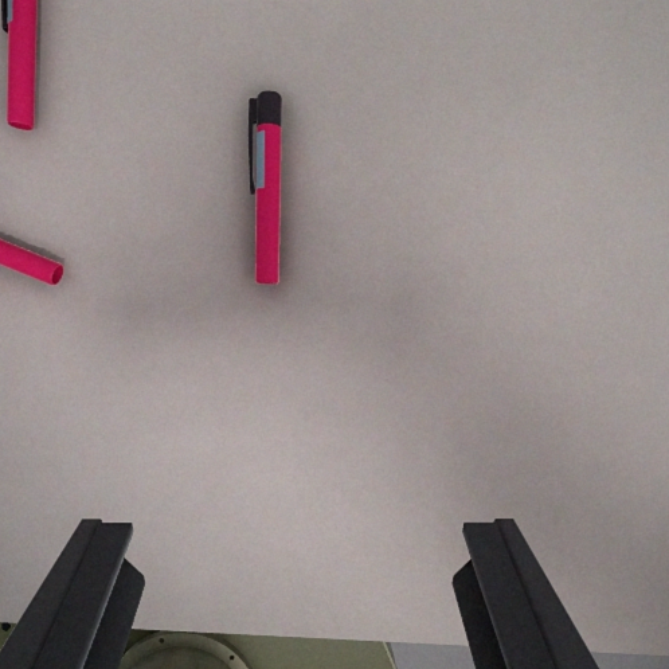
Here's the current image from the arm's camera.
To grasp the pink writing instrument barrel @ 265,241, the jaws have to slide left.
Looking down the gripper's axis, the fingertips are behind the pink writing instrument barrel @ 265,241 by 129 millimeters.
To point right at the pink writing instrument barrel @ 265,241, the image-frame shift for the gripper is up.
